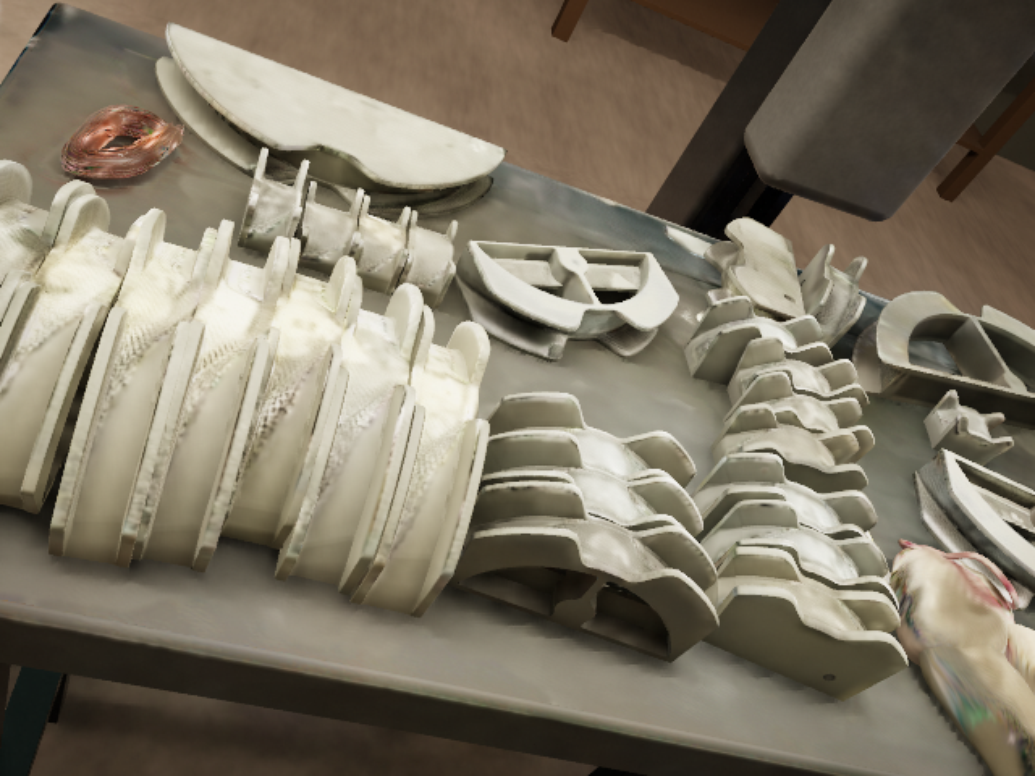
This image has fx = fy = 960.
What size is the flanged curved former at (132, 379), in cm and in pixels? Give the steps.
Real span ≈ 14.8 cm
Endpoints: (85, 559), (169, 244)
Span in the image = √((169 − 85)² + (559 − 244)²) = 326 px
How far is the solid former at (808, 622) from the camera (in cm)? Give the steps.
Real span ≈ 5.5 cm
Endpoints: (785, 677), (825, 585)
Span in the image = √((825 − 785)² + (677 − 585)²) = 100 px
Distance from the camera = focal length × real span / span in the image = 960 × 5.5 / 100 = 52.8 cm
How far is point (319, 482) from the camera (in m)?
0.409
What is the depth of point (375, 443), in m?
0.434
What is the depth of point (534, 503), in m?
0.456
